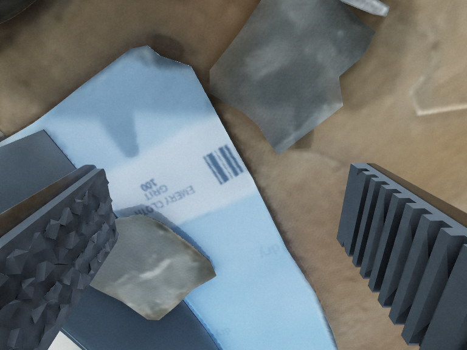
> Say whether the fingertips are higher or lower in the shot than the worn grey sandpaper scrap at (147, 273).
higher
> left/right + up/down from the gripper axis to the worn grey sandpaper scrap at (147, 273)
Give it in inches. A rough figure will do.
left 2; down 2
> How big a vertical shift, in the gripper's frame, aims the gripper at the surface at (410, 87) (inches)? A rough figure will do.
up 1
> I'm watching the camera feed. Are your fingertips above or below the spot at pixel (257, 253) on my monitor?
above
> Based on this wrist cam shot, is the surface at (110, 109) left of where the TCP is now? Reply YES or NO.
YES
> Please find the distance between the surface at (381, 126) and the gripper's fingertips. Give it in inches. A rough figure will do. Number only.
3
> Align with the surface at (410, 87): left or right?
right
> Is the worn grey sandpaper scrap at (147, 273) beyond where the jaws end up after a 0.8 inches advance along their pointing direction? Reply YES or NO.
YES
